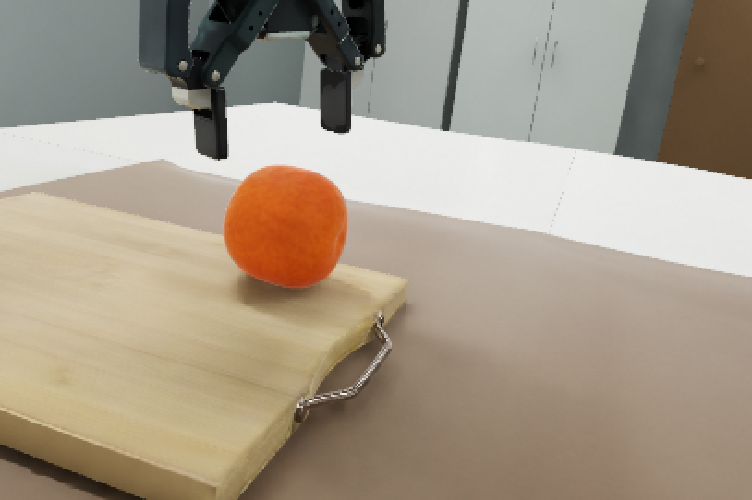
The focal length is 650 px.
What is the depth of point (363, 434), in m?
0.290
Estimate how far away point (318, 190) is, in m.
0.373
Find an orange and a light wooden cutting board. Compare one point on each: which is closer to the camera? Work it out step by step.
Orange: at (281, 205), depth ≈ 36.3 cm
Light wooden cutting board: at (206, 397), depth ≈ 27.3 cm
Comparison: 27.3 < 36.3
Closer to the camera: light wooden cutting board
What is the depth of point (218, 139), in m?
0.335
